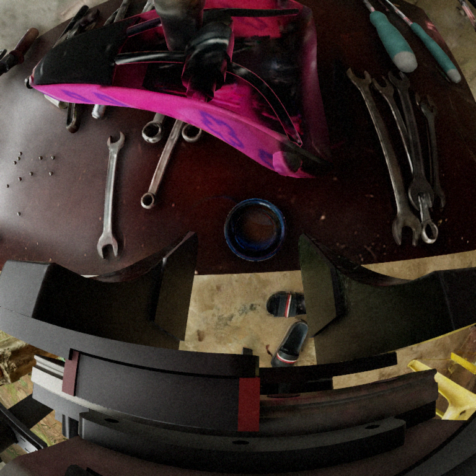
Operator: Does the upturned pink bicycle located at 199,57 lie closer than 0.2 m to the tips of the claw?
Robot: Yep
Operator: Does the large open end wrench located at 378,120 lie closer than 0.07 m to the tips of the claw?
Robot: Nope
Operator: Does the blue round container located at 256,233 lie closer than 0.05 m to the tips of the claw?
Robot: Yep
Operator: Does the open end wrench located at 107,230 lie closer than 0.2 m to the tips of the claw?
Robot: Yep
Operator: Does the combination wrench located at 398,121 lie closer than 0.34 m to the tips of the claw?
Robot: Yep
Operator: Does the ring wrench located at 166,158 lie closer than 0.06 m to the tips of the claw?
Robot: Nope
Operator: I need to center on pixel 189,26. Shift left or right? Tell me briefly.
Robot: Left, that's it.
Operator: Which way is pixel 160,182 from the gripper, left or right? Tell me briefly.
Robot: Easy: left.
